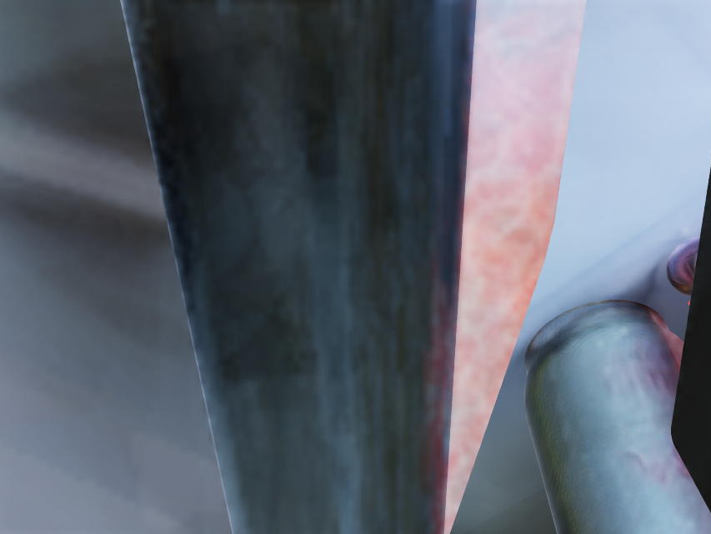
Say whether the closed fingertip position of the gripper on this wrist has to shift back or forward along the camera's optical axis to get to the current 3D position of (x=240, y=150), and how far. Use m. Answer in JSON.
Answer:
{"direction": "back", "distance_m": 0.028}

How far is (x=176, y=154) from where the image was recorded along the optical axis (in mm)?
36

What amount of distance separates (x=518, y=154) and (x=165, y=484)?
0.120 m

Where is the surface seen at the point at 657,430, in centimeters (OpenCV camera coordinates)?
(45.3, 24.5, 143.9)

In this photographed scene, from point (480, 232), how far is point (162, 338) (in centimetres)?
14.0

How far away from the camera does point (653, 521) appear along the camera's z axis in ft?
4.396

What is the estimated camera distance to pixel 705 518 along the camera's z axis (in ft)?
4.362

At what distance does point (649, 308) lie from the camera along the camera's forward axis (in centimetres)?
168.9

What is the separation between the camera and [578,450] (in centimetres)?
148.2

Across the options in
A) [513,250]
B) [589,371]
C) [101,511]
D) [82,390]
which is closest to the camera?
[513,250]

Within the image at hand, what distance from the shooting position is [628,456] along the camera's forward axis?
55.94 inches

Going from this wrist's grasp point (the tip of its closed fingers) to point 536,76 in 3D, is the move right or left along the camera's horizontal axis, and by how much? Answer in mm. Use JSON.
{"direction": "right", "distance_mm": 26}

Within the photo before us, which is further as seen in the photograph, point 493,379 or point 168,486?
point 168,486

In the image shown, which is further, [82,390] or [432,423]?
[82,390]

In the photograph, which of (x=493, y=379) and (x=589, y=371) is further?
(x=589, y=371)

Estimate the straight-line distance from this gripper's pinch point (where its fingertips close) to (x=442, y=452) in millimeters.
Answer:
22

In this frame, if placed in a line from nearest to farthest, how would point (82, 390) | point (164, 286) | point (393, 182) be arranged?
point (393, 182), point (82, 390), point (164, 286)

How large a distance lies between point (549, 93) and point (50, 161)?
0.179m

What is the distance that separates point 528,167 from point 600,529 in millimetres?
1344

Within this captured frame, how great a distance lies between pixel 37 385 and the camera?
0.230 meters

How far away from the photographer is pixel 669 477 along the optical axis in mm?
1378

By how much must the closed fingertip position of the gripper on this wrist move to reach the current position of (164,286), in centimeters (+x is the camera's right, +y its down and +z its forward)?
(-4.8, 0.4, 18.8)

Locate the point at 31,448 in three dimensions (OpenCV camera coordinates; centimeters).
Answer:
(-7.4, 4.1, 21.8)

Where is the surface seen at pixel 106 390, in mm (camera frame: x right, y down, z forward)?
(-60, 29, 228)

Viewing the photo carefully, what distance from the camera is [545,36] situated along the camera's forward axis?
13.0 cm

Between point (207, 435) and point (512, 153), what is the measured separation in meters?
0.120

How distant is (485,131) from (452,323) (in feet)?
0.226
